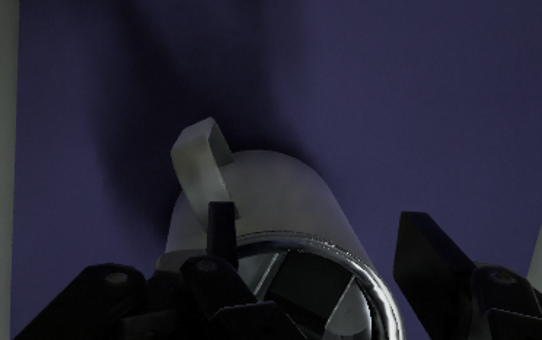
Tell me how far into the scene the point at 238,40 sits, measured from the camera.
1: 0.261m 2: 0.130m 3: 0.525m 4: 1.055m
1: 0.261m
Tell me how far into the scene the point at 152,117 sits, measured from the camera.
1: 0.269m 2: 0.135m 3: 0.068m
1: 0.269m
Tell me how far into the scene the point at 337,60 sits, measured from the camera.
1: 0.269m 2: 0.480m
1: 0.269m
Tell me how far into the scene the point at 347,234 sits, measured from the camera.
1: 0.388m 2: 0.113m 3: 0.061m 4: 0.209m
4: 0.209m
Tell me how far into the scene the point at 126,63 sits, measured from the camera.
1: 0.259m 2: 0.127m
1: 0.259m
